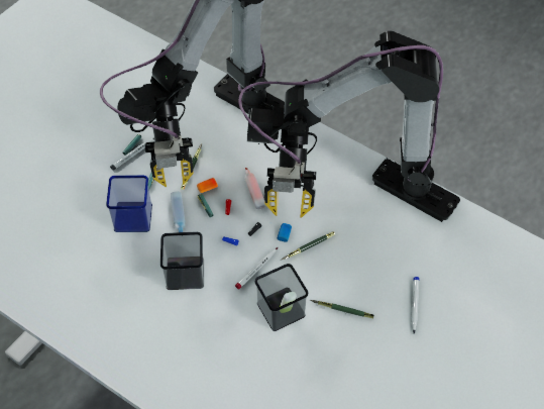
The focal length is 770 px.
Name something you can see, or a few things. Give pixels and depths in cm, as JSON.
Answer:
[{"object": "dark grey pen holder", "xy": [184, 268], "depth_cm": 154.8}, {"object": "blue pen holder", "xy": [127, 200], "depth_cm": 174.3}]

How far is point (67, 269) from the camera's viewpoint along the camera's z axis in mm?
1653

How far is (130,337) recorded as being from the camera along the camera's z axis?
156.6 centimetres

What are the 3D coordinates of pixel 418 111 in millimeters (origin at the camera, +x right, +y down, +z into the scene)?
(285, -181, 1499)

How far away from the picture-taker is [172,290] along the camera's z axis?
1.63m

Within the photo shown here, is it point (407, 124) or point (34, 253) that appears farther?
point (34, 253)

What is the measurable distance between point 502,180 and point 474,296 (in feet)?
4.99

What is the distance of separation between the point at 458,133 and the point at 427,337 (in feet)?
5.75

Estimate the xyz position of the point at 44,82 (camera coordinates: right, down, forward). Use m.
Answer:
(-0.564, -0.304, 1.951)

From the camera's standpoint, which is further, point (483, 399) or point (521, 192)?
point (521, 192)

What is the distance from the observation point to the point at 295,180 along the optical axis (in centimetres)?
152.9

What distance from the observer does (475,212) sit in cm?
174.4

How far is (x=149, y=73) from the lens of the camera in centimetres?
197.3

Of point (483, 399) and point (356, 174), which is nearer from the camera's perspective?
point (483, 399)

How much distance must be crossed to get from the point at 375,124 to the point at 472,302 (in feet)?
5.46

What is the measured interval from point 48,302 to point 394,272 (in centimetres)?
72.7

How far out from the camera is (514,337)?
1.57m

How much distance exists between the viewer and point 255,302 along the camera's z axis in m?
1.61
